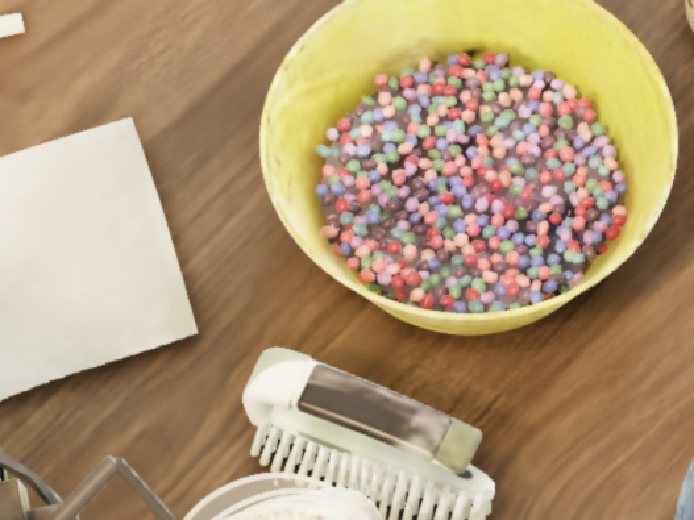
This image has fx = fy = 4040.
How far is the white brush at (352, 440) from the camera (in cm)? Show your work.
Actual size ≈ 11.0 cm
Edges: (243, 392), (489, 501)
Size in the image = √((489 - 243)² + (501 - 392)²) = 269 px
Distance = focal length × actual size / size in the image = 4040 × 11.0 / 269 = 165.2 cm
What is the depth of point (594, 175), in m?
1.723
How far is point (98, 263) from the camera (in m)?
1.736
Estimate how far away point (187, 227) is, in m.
1.748
